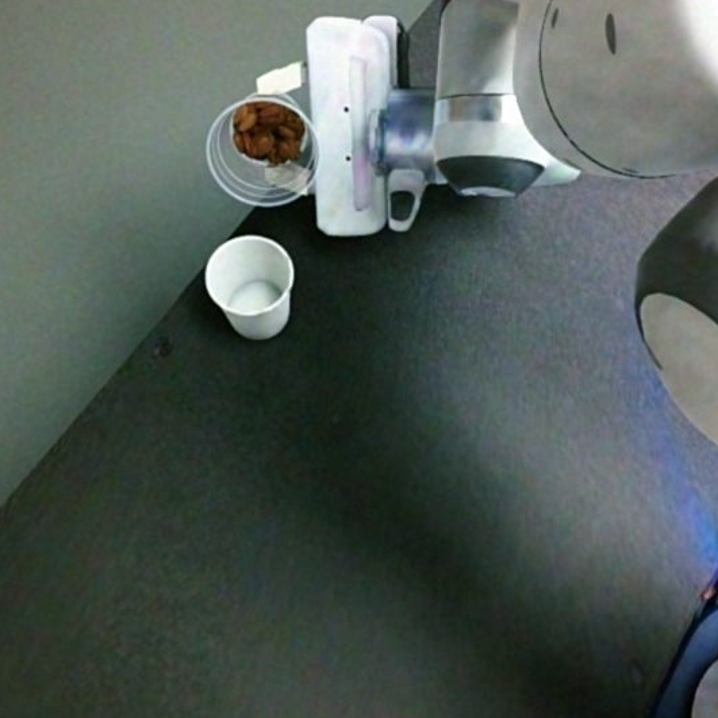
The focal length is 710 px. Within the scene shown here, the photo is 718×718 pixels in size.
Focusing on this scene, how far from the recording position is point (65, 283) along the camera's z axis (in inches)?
63.16

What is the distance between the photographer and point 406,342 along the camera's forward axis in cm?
75.3

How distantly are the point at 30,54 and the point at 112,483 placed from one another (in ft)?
5.095

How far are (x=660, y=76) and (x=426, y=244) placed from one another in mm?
551

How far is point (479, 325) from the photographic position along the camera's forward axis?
762 mm

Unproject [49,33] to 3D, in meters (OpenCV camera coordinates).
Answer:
(-0.805, -0.848, 1.832)

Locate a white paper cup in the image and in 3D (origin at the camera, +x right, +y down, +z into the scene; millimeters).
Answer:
[244, 296], at (-122, -67, 758)

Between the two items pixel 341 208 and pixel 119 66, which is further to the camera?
pixel 119 66

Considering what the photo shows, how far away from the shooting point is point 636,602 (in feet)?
2.215

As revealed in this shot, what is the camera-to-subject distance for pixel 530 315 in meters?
0.767

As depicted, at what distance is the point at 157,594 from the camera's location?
26.16 inches

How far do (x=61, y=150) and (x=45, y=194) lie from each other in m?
0.124

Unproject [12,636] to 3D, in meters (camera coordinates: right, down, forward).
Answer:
(-0.312, 0.250, 0.649)

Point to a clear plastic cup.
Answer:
[248,188]

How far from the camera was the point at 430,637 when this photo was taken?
66.0 cm

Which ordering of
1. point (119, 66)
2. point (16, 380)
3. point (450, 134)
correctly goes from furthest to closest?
point (119, 66) → point (16, 380) → point (450, 134)

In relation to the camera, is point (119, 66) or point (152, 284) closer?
point (152, 284)

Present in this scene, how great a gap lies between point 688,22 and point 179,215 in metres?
1.556

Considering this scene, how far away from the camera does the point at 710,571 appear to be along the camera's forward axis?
68.6 centimetres
